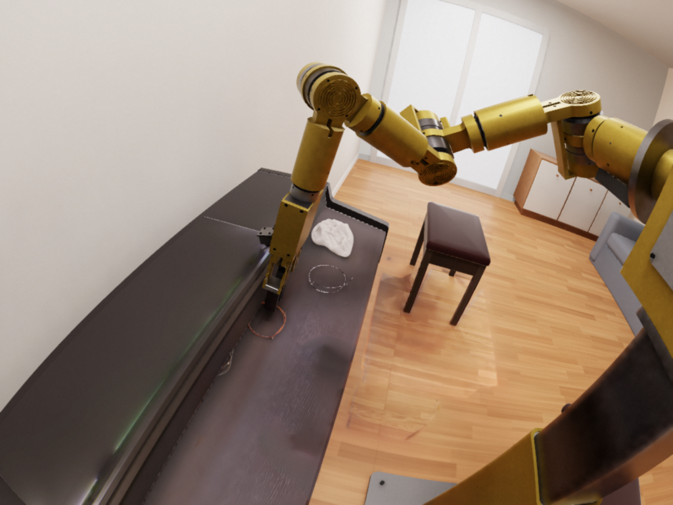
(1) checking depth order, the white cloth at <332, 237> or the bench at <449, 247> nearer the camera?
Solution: the white cloth
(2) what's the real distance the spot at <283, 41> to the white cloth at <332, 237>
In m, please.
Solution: 0.714 meters
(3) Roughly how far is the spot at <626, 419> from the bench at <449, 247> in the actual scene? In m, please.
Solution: 1.263 meters
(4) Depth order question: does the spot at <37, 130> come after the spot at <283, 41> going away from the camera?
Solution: nope
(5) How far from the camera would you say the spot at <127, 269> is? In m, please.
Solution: 0.561 meters
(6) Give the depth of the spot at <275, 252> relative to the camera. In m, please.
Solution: 0.481 meters
